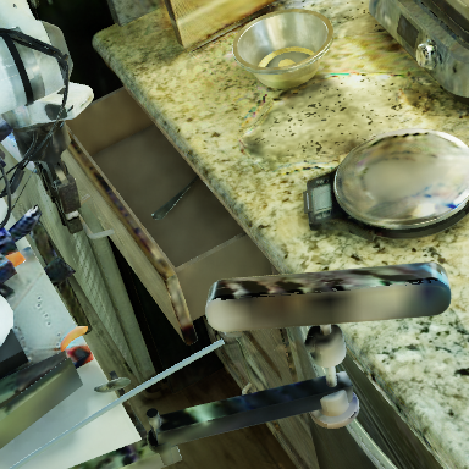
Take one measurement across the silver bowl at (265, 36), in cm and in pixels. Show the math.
True size ≈ 13.9 cm
Edge pixels: (233, 52), (333, 27)
Size in pixels = √((333 − 233)² + (52 − 27)²) = 103 px
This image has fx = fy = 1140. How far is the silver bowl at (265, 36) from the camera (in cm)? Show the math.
Depth = focal length × true size / size in pixels = 1140 × 13.9 / 103 = 153.8 cm
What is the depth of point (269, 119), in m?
1.546
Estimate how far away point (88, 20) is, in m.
1.806
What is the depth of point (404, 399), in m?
1.183
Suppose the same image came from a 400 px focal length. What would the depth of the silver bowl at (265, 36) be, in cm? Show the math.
Depth = focal length × true size / size in pixels = 400 × 13.9 / 103 = 54.0 cm
